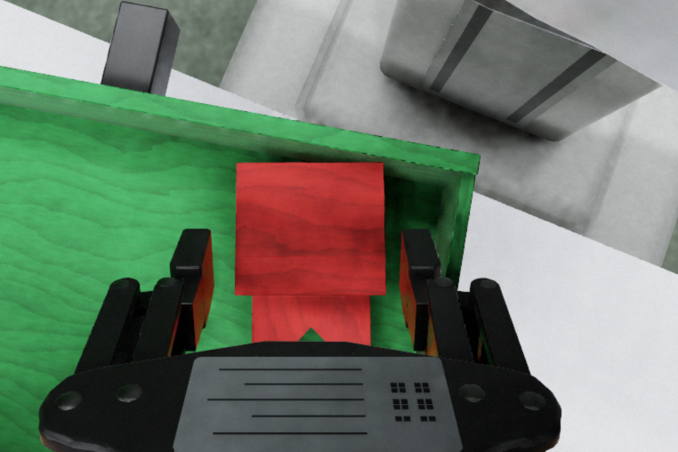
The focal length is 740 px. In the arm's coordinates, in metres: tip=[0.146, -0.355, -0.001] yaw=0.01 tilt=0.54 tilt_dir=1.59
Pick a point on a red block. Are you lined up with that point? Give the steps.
Red block: pixel (282, 207)
Going straight down, the gripper lands at: (308, 262)
Gap right in the image ≈ -0.008 m
Gap up in the image ≈ 0.016 m
Image right, in the arm's axes = (cos(yaw), sin(yaw)) = (cos(0.01), sin(0.01)) = (1.000, 0.010)
Image up, in the arm's axes = (-sin(yaw), cos(yaw)) = (-0.010, 1.000)
Move = gap right × image right + gap up × image up = -0.008 × (1.000, 0.010) + 0.016 × (-0.010, 1.000) = (-0.008, 0.016) m
Goal = tip + move = (0.146, -0.355) + (-0.008, 0.016) = (0.138, -0.339) m
Length of the move = √((-0.008)² + 0.016²) = 0.018 m
Lined up (within 0.02 m)? 0.018 < 0.02, so yes
